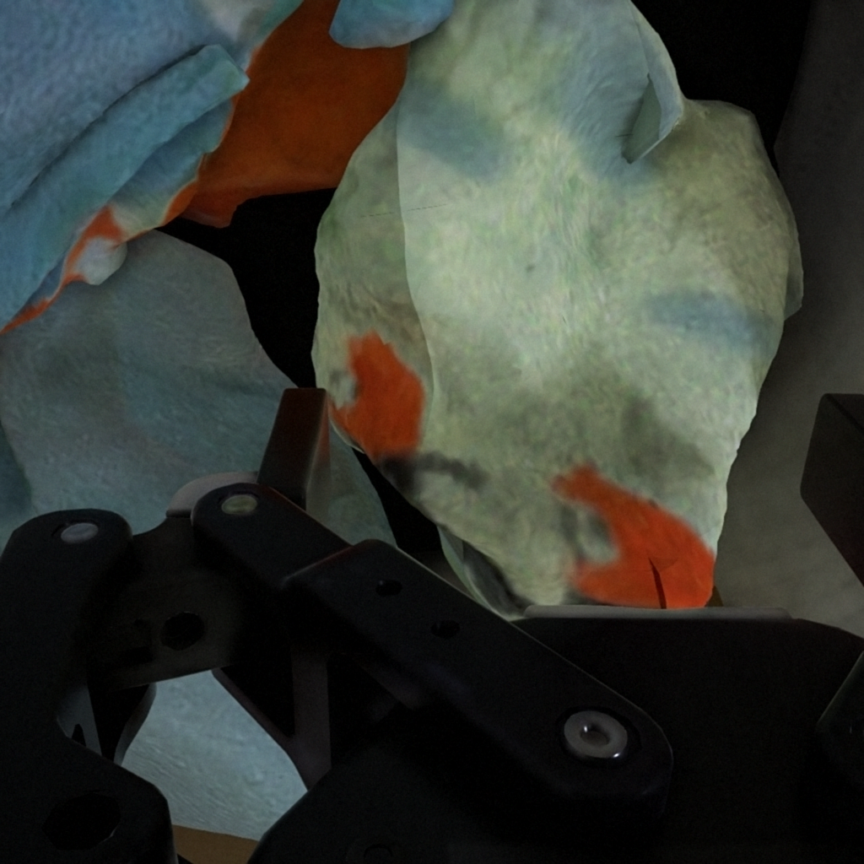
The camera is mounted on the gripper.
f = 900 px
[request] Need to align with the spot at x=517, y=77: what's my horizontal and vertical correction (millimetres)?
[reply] left 9 and up 58
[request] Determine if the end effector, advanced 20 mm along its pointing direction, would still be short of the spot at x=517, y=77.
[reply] no
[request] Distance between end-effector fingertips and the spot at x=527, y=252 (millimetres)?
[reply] 30
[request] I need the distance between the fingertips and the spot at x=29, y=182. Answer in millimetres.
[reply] 109
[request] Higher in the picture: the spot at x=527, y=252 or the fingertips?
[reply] the spot at x=527, y=252
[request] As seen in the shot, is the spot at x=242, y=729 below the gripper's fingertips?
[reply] yes
